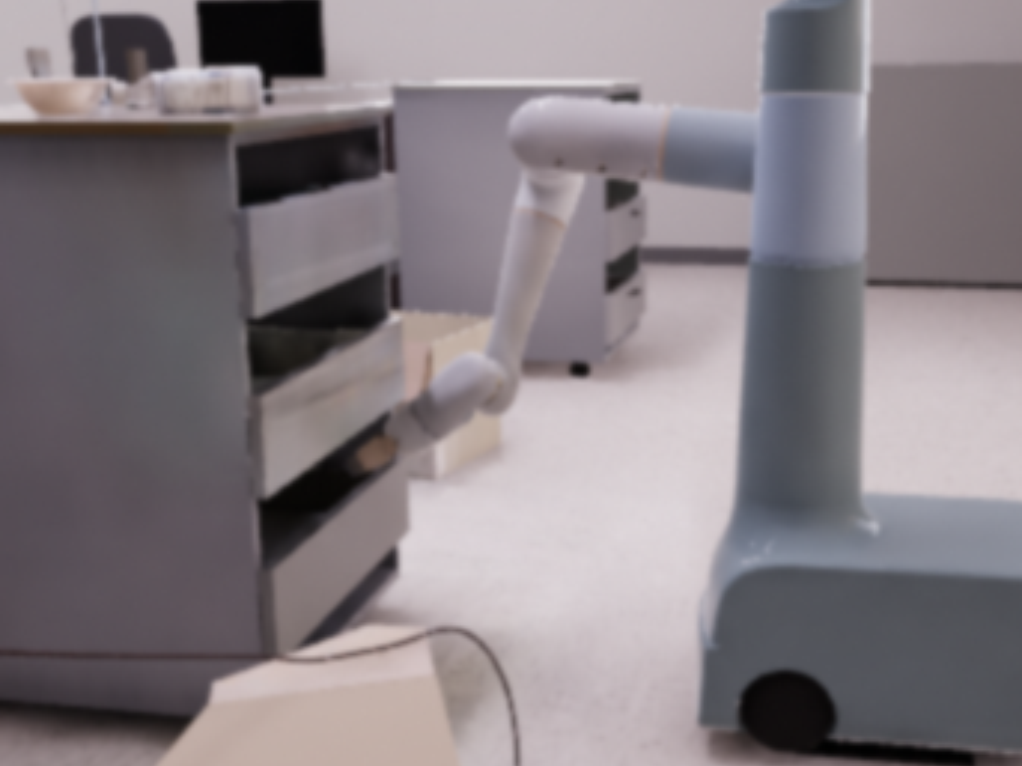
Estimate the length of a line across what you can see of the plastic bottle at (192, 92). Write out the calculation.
True span: about 18.1 cm
Edges: (125, 96), (261, 89)
Span in pixels = sqrt((261 - 125)^2 + (96 - 89)^2) = 136 px
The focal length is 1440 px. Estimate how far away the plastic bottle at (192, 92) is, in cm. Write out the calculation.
Distance from the camera = focal length * true span / span in pixels = 1440 * 18.1 / 136 = 191.6 cm
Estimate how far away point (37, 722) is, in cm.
210.8
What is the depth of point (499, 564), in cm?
274.3
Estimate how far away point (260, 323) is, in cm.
246.0
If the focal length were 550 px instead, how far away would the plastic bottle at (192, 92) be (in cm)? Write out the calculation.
Distance from the camera = focal length * true span / span in pixels = 550 * 18.1 / 136 = 73.2 cm
